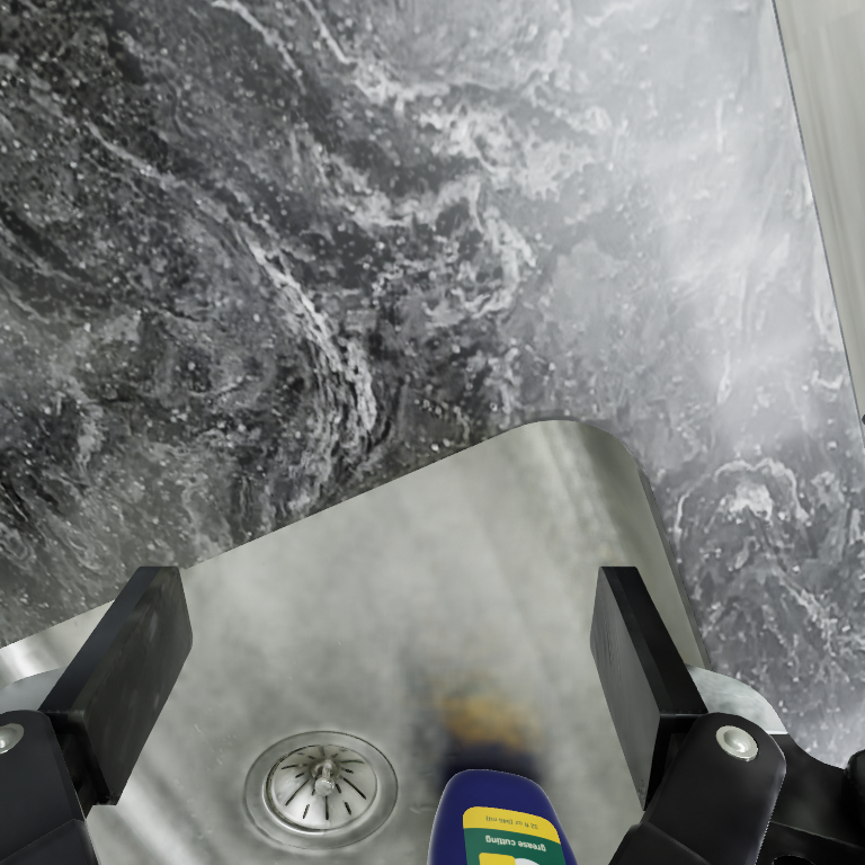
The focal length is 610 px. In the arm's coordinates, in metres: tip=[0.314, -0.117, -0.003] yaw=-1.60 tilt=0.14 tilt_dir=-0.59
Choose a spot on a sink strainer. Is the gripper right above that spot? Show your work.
Sink strainer: at (299, 793)
Spot straight below the gripper: (391, 441)
Gap right in the image ≈ -0.079 m
Gap up in the image ≈ -0.346 m
Image right, in the arm's axes = (cos(yaw), sin(yaw)) = (cos(-1.60), sin(-1.60)) = (-0.029, -1.000)
Image up, in the arm's axes = (-sin(yaw), cos(yaw)) = (1.000, -0.029)
Move = gap right × image right + gap up × image up = -0.079 × (-0.029, -1.000) + (-0.346) × (1.000, -0.029) = (-0.344, 0.089) m
Goal = tip + move = (0.314, -0.117) + (-0.344, 0.089) = (-0.030, -0.028) m
Distance to move = √((-0.344)² + 0.089²) = 0.355 m
Lined up (within 0.02 m)? 0.355 ≥ 0.02, so no
